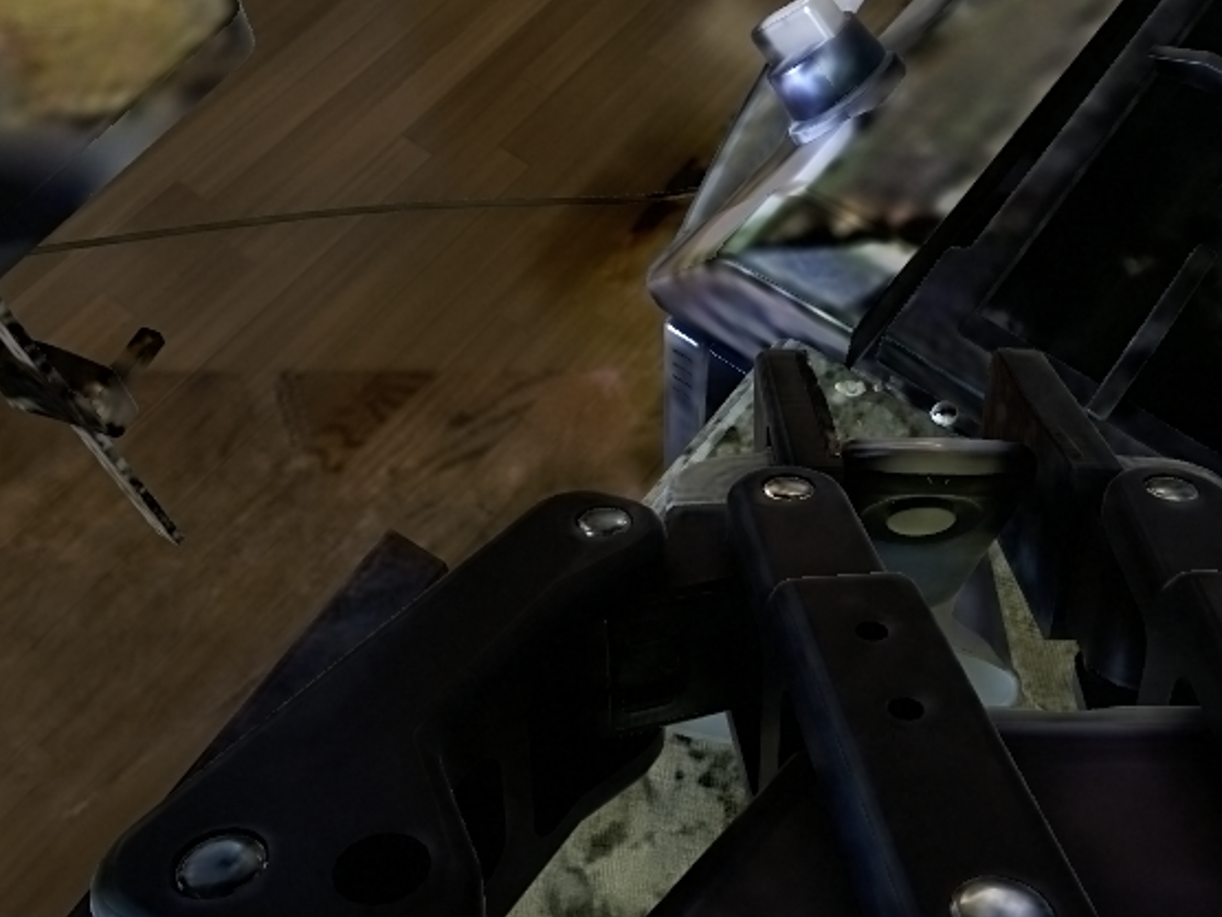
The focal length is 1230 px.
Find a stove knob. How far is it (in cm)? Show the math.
Position in the image: (814, 64)
Edge pixels: (769, 81), (863, 22)
Apparent size = sqrt((863 - 769)^2 + (81 - 22)^2) = 111 px
Physical size: about 3.9 cm
Distance = focal length * physical size / apparent size = 1230 * 3.9 / 111 = 43.2 cm
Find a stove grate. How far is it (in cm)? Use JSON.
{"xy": [946, 357], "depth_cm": 38.2}
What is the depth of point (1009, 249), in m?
0.401
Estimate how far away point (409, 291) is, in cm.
149.8
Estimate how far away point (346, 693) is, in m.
0.091
